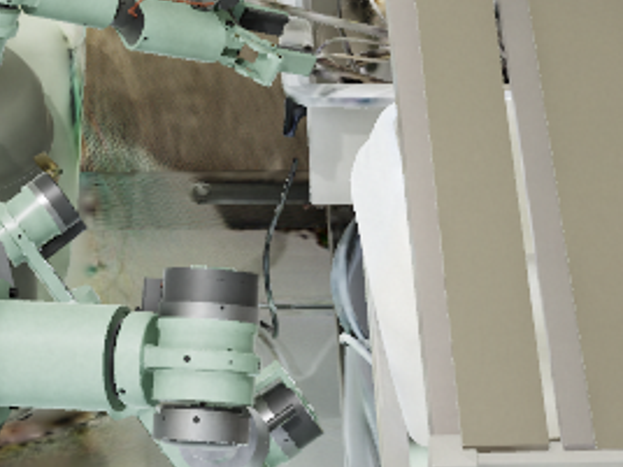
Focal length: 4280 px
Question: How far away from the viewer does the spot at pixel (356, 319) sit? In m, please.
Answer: 4.44 meters

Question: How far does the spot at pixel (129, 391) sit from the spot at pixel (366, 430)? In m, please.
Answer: 0.82 meters

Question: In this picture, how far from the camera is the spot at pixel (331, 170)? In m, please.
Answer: 4.33 meters

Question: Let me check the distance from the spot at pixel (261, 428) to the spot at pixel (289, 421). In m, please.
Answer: 0.18 meters

